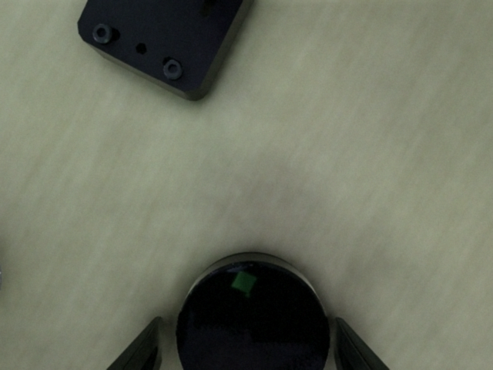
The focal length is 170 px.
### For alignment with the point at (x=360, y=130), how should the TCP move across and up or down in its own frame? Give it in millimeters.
right 66, then up 104

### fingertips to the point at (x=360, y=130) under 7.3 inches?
Yes

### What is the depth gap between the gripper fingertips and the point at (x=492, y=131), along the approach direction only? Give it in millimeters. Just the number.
39

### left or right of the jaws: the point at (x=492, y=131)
right

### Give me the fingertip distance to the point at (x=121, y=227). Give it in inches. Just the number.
3.7

